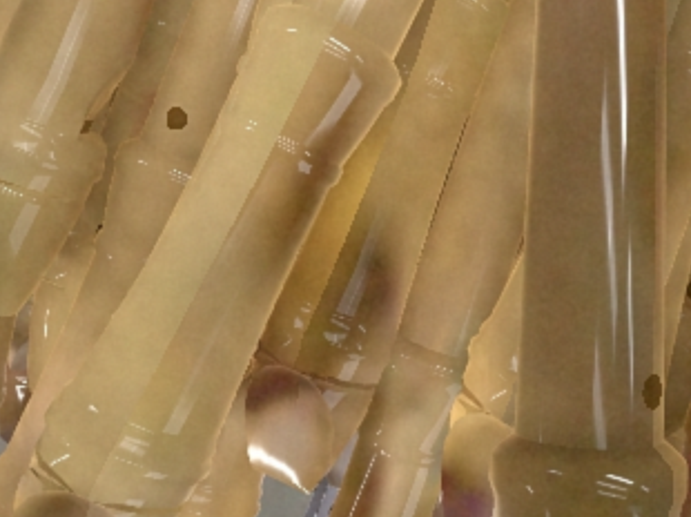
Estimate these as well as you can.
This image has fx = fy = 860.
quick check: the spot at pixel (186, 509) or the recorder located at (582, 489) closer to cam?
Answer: Going with the recorder located at (582, 489).
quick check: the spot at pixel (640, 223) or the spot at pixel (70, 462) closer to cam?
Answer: Going with the spot at pixel (640, 223).
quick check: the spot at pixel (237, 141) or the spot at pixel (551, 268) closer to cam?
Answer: Going with the spot at pixel (551, 268).
